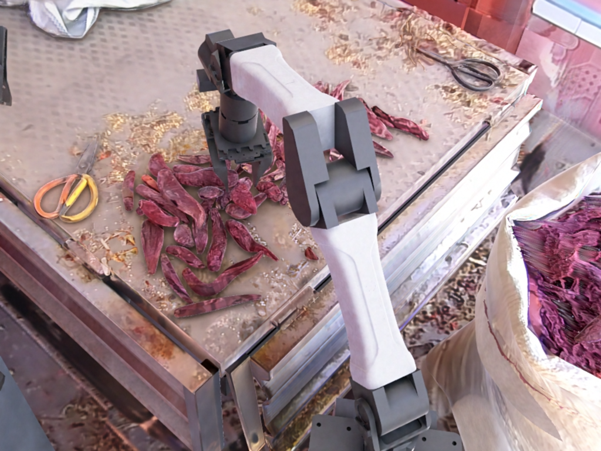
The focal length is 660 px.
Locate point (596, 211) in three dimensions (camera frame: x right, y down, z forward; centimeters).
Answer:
(47.4, -2.3, 105.5)

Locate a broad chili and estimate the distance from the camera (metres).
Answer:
(150, 247), 1.039 metres

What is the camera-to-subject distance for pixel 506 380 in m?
1.002

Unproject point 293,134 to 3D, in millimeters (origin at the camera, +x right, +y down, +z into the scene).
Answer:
(-8, -95, 686)

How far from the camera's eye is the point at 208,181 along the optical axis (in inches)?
44.72

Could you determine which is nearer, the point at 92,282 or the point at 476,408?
the point at 92,282

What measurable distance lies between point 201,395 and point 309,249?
0.942 ft

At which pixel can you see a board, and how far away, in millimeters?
(137, 368), 1144 millimeters

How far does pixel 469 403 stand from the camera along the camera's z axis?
1.371 m

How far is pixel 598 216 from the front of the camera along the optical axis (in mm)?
1074

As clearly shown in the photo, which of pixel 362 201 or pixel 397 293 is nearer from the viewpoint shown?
pixel 362 201

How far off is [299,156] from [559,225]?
1.819ft

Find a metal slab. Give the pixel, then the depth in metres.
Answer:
(461, 194), 1.302 metres

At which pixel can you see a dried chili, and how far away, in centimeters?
(180,236), 106.6 centimeters

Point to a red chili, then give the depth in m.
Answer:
(242, 198), 1.100 m

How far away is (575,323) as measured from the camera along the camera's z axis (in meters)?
1.032

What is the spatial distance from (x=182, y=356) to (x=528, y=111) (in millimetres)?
875

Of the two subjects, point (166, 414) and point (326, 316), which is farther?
point (166, 414)

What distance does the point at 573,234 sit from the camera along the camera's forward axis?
1080 millimetres

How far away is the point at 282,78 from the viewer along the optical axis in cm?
77.2

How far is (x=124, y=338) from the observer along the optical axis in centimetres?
105.5

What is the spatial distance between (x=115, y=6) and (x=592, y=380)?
3.999 feet

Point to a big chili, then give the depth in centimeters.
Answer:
(179, 194), 110.7 centimeters
